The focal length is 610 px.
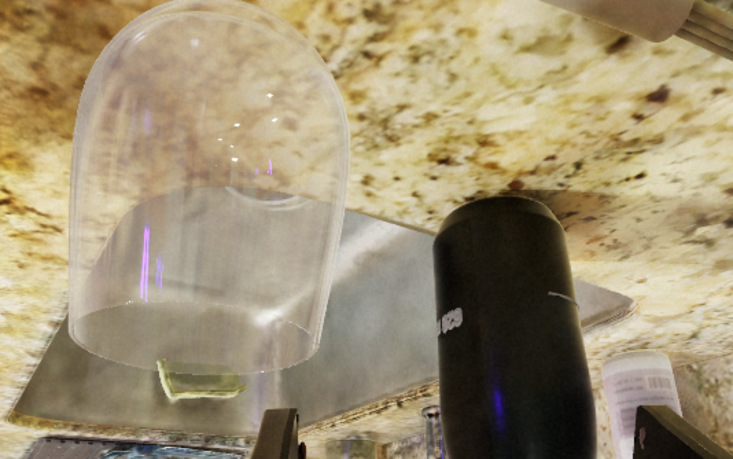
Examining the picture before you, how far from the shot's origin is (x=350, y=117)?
253 mm

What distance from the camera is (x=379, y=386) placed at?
79.7cm

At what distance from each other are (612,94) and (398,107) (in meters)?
0.085

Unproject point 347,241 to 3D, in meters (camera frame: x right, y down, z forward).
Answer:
(-0.024, 0.019, 0.864)

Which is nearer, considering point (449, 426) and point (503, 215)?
point (449, 426)

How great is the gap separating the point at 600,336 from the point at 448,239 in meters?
0.278

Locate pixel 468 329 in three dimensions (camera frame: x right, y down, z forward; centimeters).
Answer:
(4.7, 4.6, 27.2)

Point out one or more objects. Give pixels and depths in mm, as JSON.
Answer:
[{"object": "dark bottle", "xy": [511, 351], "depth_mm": 257}, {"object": "clear drinking glass", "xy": [161, 204], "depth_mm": 149}]

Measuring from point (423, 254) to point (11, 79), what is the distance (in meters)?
0.579

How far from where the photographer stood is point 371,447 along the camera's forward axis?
94.1 centimetres

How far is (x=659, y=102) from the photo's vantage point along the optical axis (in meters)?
0.244

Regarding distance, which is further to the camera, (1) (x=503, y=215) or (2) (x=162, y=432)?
(2) (x=162, y=432)

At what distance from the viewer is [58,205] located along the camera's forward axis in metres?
0.312

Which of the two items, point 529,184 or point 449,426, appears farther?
point 529,184

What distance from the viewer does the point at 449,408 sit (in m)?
0.267

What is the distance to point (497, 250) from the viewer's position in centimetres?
28.2

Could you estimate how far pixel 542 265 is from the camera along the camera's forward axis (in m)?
0.279

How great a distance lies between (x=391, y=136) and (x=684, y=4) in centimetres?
12.2
